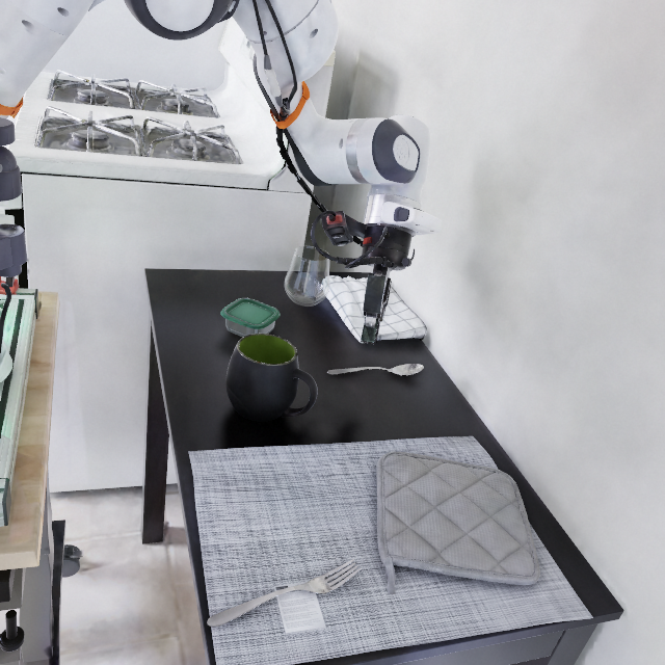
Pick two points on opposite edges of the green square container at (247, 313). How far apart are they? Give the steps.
Actual size ≈ 9.6 cm
Edges: (224, 308), (273, 328)
Size in the image = √((273 - 224)² + (328 - 308)²) = 53 px
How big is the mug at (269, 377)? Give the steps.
Actual size ≈ 12.9 cm
Edges: (261, 333), (277, 418)
Size in the image = √((277 - 261)² + (418 - 333)²) = 86 px
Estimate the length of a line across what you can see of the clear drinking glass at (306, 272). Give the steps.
Actual size ≈ 12.2 cm
Edges: (306, 245), (306, 306)
Size in the image = 306 - 245 = 61 px
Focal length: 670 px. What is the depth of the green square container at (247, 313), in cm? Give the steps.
Distance = focal length · actual size / size in the image = 670 · 9.6 / 53 = 121.4 cm
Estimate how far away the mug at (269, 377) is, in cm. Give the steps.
Distance = focal length · actual size / size in the image = 670 · 12.9 / 86 = 100.5 cm
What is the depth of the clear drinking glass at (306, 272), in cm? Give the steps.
Distance = focal length · actual size / size in the image = 670 · 12.2 / 61 = 134.0 cm
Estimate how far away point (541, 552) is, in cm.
87.8
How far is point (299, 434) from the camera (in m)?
0.998
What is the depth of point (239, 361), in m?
0.956
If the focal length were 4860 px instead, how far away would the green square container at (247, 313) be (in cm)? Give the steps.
Distance = focal length · actual size / size in the image = 4860 · 9.6 / 53 = 880.3 cm
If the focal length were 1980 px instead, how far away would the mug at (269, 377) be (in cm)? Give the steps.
Distance = focal length · actual size / size in the image = 1980 · 12.9 / 86 = 297.0 cm
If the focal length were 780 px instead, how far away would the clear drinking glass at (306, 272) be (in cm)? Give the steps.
Distance = focal length · actual size / size in the image = 780 · 12.2 / 61 = 156.0 cm
